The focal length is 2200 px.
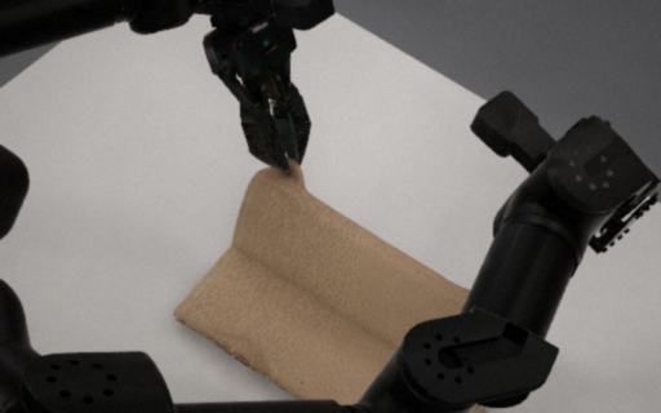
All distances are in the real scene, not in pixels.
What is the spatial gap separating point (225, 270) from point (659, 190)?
129.9 centimetres

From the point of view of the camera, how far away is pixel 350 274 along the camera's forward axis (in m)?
2.290

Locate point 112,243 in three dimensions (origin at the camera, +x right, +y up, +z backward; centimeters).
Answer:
(-24.4, -4.1, -246.2)

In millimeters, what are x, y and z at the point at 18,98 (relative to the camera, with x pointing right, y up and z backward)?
(-372, 129, -2623)

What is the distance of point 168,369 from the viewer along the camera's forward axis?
2340 millimetres

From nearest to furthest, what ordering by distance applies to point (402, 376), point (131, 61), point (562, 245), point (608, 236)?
point (402, 376) < point (562, 245) < point (608, 236) < point (131, 61)

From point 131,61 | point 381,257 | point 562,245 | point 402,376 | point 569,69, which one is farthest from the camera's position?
point 569,69

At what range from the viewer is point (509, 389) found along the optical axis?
174.0 centimetres

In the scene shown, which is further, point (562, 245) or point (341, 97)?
point (341, 97)

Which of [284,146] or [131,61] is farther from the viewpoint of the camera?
[131,61]

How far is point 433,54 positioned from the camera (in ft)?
12.282

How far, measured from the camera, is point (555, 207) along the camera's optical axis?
6.201ft

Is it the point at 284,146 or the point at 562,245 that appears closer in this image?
the point at 562,245

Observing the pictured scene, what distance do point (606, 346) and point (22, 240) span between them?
2.184 feet

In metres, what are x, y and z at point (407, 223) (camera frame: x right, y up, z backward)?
(0.085, -0.019, -2.447)

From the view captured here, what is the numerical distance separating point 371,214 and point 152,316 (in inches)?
10.71

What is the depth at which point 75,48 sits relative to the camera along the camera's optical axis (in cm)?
267.2

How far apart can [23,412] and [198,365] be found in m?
0.744

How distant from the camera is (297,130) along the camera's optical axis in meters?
2.360

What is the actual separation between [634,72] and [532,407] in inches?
59.24

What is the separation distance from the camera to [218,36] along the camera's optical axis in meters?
2.266

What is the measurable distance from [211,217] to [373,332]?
28.4cm

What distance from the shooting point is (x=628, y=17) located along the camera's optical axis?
12.370 feet
